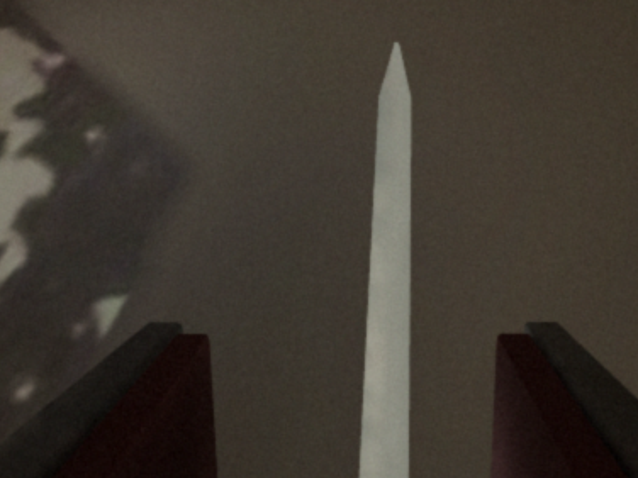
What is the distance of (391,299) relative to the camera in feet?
0.326

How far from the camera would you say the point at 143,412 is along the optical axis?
0.052 metres

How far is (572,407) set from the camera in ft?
0.166

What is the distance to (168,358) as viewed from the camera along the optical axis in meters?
0.064

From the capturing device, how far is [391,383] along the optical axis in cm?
9.0

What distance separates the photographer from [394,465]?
0.083 metres

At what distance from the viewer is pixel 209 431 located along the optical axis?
0.071 meters

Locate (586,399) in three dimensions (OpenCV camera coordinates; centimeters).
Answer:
(2.0, 1.2, 5.0)

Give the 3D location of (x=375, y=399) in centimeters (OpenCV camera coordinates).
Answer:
(0.7, 2.1, 8.9)

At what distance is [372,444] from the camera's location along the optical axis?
0.085 metres

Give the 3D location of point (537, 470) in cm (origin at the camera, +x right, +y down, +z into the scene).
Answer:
(1.6, 1.8, 5.1)

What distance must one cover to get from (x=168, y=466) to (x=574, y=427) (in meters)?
0.032

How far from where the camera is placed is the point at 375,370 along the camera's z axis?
9.2 cm
